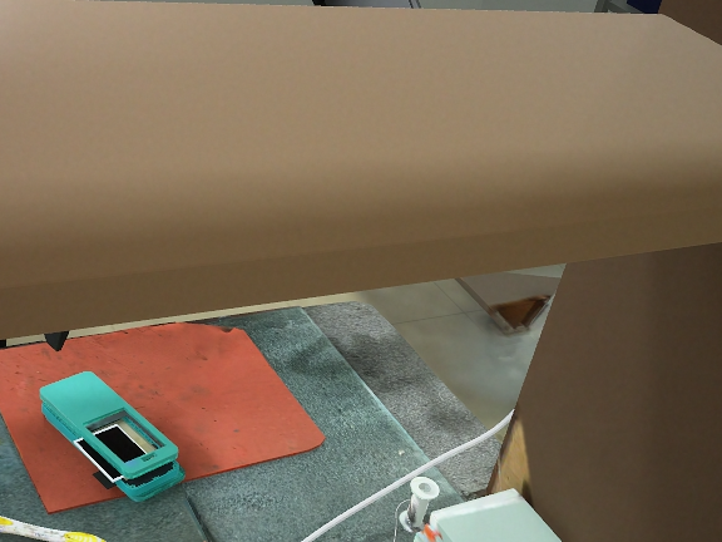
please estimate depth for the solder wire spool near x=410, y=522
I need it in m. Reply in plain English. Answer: 0.855 meters, roughly.
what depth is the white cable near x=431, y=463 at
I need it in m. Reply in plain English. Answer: Maybe 0.861 meters.
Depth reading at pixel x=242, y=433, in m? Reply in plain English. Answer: About 0.906 meters.
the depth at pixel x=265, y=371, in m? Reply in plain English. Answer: It's roughly 0.985 meters from the lens.
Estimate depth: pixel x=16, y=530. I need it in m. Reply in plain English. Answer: Pixel x=16, y=530 sits about 0.757 meters away.
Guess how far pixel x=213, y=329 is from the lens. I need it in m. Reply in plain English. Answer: Looks like 1.025 meters.
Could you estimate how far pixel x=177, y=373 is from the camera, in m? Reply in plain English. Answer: It's about 0.956 meters away.
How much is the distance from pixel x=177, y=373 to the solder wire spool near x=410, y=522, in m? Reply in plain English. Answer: About 0.253 meters, straight-line.
